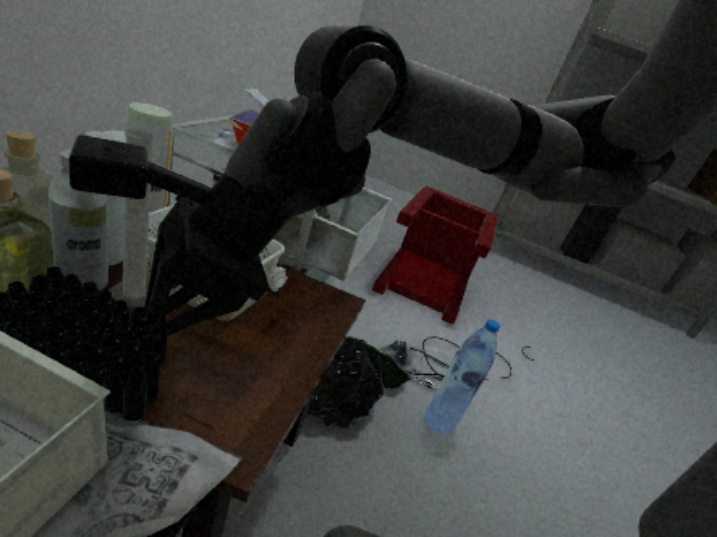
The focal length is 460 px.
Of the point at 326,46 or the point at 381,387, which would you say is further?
the point at 381,387

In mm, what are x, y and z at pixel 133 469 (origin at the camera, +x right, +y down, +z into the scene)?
(-190, 171, 375)

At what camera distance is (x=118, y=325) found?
1.519ft

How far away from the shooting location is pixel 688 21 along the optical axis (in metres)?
0.310

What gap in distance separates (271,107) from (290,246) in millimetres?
525

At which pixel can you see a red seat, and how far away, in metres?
[432,253], 1.767 metres

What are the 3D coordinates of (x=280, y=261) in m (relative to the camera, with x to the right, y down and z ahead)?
(-0.139, -0.009, 0.822)

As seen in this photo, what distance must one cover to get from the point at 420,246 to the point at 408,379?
761 millimetres

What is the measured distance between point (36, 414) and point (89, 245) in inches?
9.11

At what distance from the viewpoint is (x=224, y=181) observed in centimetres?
33.1

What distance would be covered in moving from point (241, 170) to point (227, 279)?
86mm

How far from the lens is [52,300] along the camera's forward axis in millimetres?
478

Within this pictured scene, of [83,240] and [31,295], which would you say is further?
[83,240]

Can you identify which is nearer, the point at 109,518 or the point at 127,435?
the point at 109,518

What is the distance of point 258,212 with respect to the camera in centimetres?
32.8

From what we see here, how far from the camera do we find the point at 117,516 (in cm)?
34.4

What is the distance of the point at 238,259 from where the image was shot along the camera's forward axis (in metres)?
0.341

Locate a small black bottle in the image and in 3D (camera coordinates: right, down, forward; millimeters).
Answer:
(138,395), at (-195, 114, 401)

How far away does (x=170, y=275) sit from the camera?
12.69 inches
